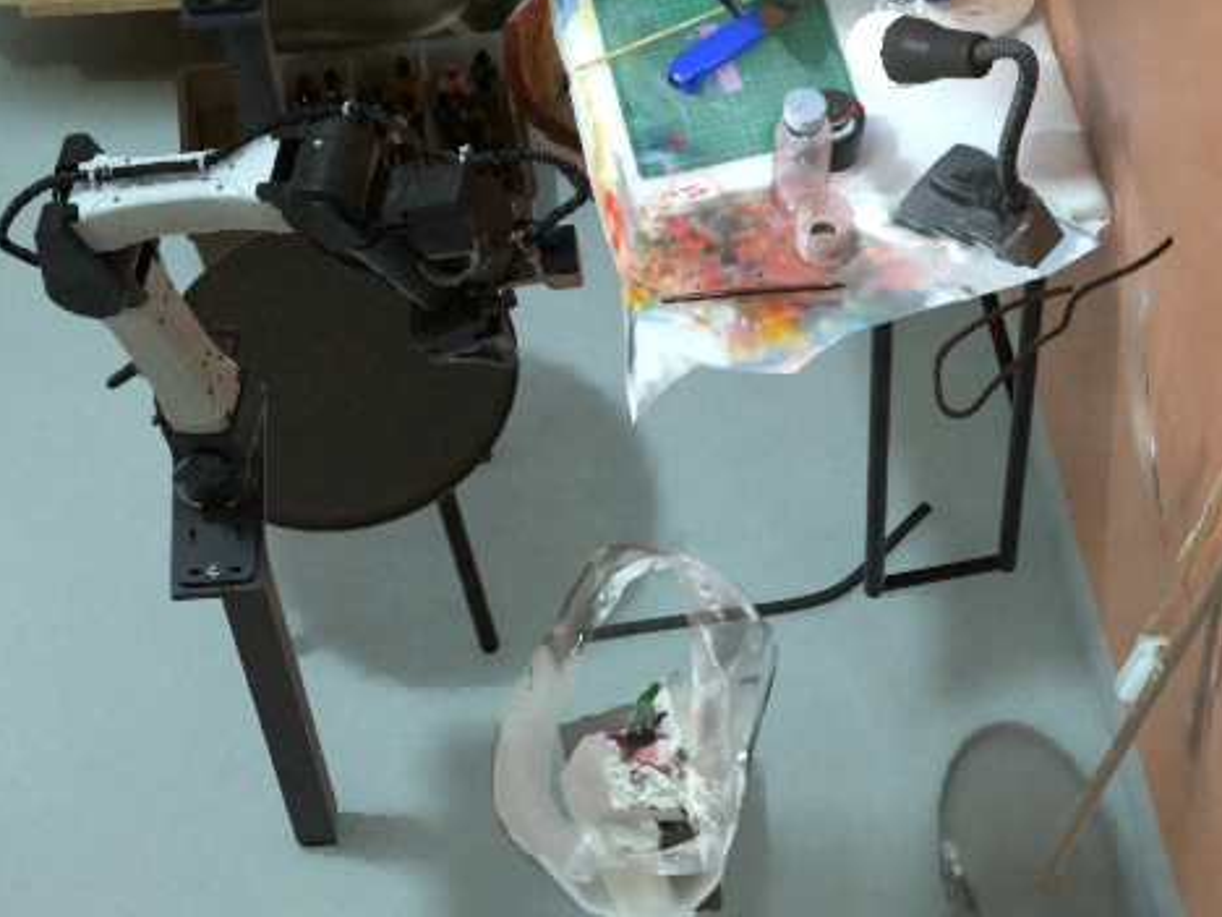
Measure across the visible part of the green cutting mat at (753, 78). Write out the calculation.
True size ≈ 22.4 cm
Opposite edges: (627, 129), (840, 44)
Size in pixels = √((840 − 627)² + (129 − 44)²) = 229 px
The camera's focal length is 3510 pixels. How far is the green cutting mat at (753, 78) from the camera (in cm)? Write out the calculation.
Depth = focal length × true size ÷ size in pixels = 3510 × 22.4 ÷ 229 = 343.3 cm
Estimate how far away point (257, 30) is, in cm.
351.0
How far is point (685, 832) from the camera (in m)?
3.561
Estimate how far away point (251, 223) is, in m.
2.656
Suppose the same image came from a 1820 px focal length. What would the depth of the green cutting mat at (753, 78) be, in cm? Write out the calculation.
Depth = focal length × true size ÷ size in pixels = 1820 × 22.4 ÷ 229 = 178.0 cm
